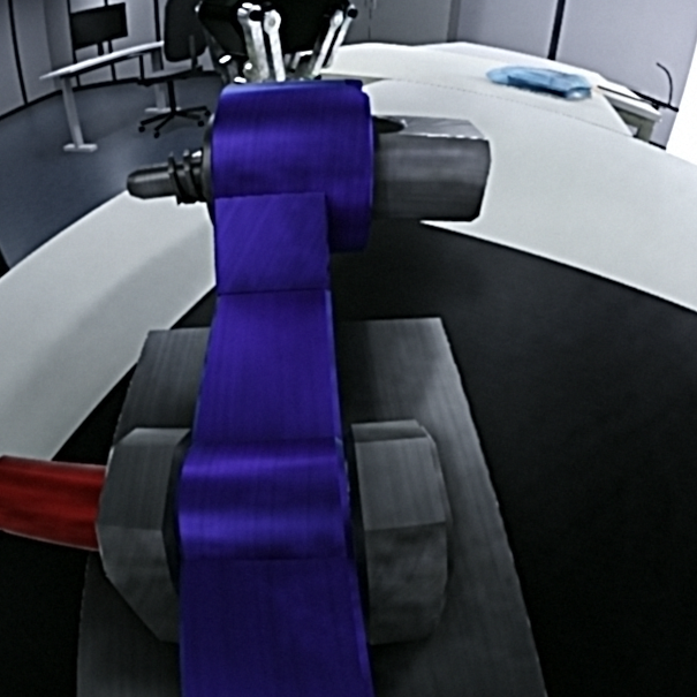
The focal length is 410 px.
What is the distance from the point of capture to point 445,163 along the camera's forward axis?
64mm

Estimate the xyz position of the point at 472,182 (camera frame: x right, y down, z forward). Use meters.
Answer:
(0.022, -0.030, 0.067)

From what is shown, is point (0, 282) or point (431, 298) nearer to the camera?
point (431, 298)

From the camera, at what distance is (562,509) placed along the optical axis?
8.3 centimetres

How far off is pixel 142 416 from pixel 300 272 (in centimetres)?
3.9

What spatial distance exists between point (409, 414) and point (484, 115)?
0.475m

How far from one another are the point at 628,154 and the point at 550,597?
50.9 cm

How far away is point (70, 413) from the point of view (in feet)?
0.419

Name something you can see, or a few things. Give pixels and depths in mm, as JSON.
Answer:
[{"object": "blue folded cloth", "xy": [557, 82], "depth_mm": 587}, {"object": "rocker", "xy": [262, 492], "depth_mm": 38}]

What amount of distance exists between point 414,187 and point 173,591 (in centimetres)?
7.0

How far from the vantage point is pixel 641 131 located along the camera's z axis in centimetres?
84.1

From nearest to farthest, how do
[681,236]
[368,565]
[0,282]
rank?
1. [368,565]
2. [0,282]
3. [681,236]

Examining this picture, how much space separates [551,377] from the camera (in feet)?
0.367

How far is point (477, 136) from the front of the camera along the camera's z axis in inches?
2.52

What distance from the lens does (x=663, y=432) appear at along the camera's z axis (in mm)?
95

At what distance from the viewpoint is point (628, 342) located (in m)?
0.122

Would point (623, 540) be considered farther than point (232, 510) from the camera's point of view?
Yes

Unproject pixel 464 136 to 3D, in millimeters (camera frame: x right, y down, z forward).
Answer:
(20, -38, 63)
